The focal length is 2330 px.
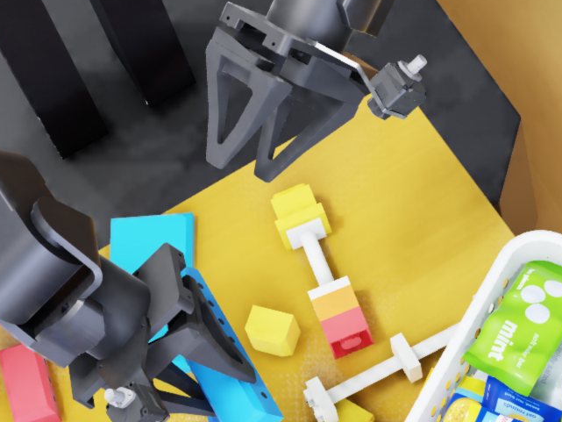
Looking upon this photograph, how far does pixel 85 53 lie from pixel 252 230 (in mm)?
458

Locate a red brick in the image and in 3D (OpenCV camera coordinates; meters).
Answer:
(17, 372), at (-0.200, 0.122, 1.766)

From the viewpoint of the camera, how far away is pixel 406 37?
2.154m

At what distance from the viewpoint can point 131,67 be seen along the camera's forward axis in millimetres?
2097

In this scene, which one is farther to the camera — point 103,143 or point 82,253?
point 103,143

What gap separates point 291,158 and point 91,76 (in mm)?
656

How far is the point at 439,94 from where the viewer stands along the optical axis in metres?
2.122

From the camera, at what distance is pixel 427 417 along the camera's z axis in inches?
63.50

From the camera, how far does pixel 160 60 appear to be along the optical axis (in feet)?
6.929

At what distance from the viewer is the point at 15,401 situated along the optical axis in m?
1.756

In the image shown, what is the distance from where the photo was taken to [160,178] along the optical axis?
2134 millimetres

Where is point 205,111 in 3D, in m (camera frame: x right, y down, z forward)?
(-0.070, -0.092, 2.156)

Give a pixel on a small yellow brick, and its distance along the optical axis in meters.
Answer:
(283, 334), 1.732 meters

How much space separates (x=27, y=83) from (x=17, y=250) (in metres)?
0.639

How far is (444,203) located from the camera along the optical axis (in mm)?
1793

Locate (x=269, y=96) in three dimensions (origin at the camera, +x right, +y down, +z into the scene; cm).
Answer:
(-0.7, -7.4, 150.6)

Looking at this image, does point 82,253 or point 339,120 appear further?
point 339,120

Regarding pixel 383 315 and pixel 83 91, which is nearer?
pixel 383 315

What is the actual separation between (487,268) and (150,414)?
442mm
